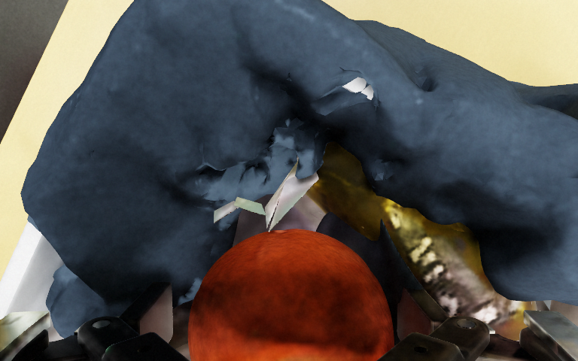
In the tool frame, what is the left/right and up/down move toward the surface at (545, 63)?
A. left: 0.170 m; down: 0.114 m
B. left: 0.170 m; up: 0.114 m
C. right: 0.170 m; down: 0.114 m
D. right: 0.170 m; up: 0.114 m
D.
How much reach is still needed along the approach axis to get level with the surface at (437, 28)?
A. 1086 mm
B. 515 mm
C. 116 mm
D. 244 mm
C.
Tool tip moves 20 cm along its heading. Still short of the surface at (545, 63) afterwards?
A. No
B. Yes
A.
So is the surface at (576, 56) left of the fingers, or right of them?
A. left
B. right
B.
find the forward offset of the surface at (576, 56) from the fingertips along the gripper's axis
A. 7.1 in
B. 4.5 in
B.
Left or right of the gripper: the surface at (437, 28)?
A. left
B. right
B.
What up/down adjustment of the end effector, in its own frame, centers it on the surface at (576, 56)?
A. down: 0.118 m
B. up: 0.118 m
B.
